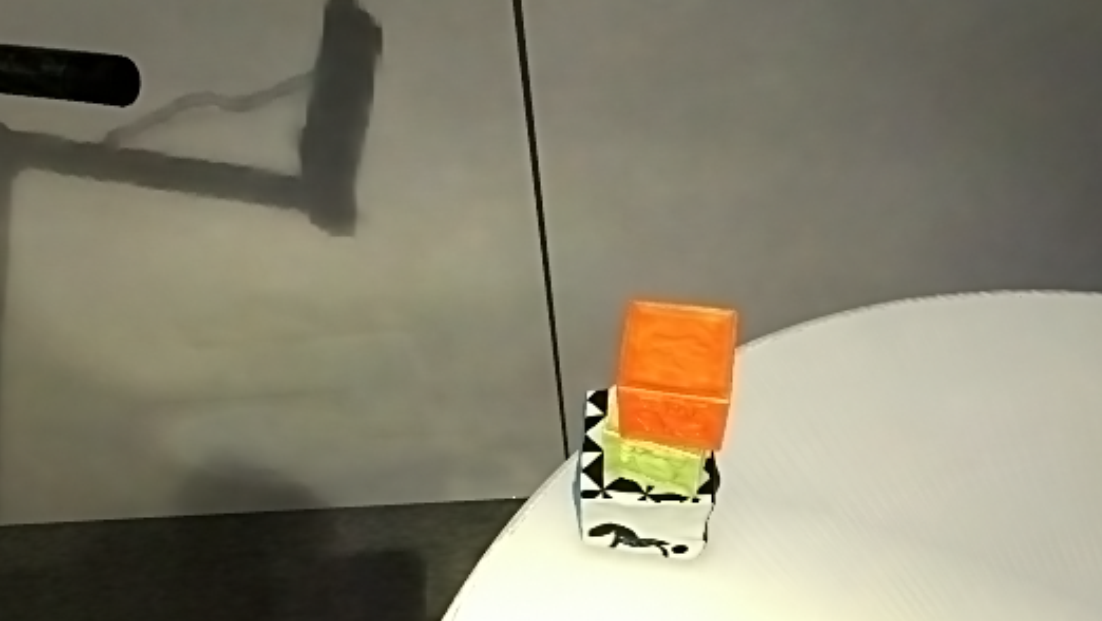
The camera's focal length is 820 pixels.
How far off is the lime green block at (x=628, y=461) from whoever took this picture? A rough figure will do.
Answer:
18 inches.
How wide does the hand have to open to take the orange block at (x=663, y=351)? A rough figure will do.
Answer:
About 2 inches across.
Compute the depth of the patterned block at (x=632, y=507) in camera coordinates. A rough figure will do.
Answer:
I'd say 19 inches.
At what distance from the camera does the orange block at (x=663, y=351) appear? A rough figure will do.
Answer:
That's 16 inches.
